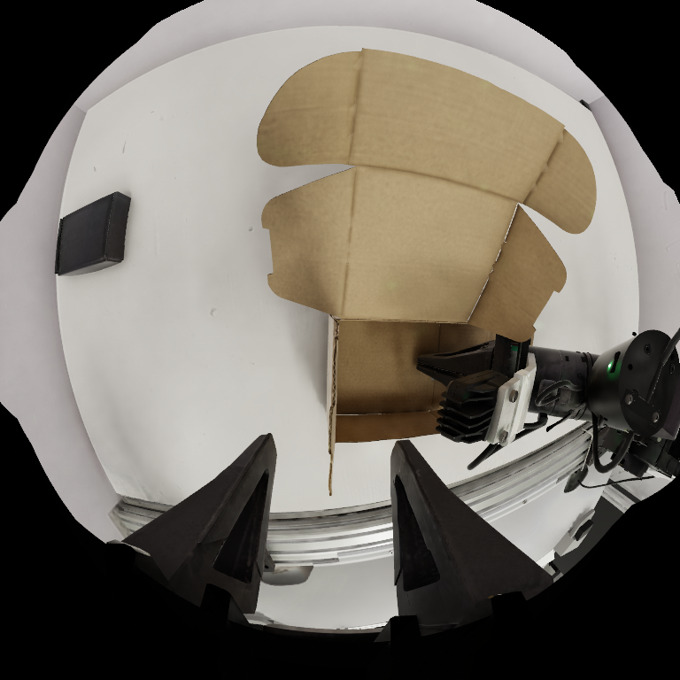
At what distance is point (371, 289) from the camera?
0.511ft

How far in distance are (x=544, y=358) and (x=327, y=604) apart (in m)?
0.56

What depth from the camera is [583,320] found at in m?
0.26

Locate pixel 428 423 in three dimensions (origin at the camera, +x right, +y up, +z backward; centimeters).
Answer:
(8.3, -7.8, -21.7)

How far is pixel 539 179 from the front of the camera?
0.09m

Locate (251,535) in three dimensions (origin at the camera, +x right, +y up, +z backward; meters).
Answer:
(-0.033, -0.073, -0.070)

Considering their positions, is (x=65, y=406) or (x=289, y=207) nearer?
(x=289, y=207)

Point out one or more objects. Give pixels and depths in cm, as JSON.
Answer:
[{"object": "black rectangular box", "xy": [96, 221], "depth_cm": 16.9}, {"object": "brown unfolded cardboard box", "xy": [428, 136], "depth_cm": 8.3}]

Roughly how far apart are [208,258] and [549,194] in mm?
278

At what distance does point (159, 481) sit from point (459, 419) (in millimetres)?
377

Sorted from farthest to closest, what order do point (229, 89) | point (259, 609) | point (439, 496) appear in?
point (259, 609) → point (229, 89) → point (439, 496)

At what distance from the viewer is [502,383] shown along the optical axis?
0.12 metres

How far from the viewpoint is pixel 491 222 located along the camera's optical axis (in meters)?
0.12

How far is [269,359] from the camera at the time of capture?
236 millimetres

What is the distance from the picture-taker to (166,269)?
21.3 cm

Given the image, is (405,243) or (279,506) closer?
(405,243)

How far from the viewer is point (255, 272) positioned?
222 millimetres

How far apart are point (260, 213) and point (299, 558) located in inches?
17.59
